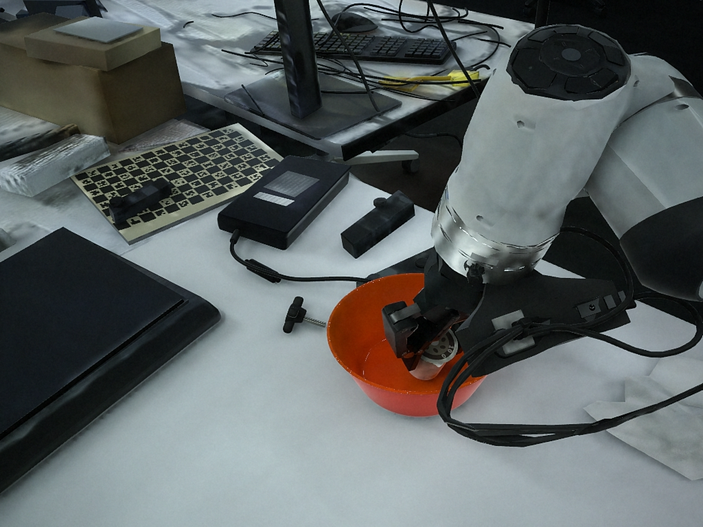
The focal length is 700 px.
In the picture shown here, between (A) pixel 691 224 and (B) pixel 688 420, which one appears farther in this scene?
(B) pixel 688 420

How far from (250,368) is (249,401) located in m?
0.05

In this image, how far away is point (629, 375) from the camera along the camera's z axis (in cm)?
71.3

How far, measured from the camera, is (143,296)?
0.81 m

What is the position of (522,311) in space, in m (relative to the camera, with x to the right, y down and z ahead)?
(0.125, 0.035, 0.513)

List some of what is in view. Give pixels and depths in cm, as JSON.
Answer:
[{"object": "long white box", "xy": [42, 176], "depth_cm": 107.3}, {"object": "black elongated block", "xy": [351, 239], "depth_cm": 89.8}, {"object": "grey rectangular slab", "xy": [84, 40], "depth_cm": 115.9}]

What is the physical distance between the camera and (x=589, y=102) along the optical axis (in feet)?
1.32

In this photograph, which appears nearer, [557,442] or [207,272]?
[557,442]

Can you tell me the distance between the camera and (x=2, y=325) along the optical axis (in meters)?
0.79

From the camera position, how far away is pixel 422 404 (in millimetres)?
645

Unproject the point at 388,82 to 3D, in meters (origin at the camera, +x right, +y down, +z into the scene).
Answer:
(0.070, -0.345, 1.346)

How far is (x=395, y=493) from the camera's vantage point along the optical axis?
617 mm

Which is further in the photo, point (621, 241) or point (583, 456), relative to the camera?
point (583, 456)

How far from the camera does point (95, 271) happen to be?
862 millimetres

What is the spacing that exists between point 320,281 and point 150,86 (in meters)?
0.58

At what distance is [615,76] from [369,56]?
3.643 feet

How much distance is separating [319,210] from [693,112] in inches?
23.50

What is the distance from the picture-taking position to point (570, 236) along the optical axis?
226.0cm
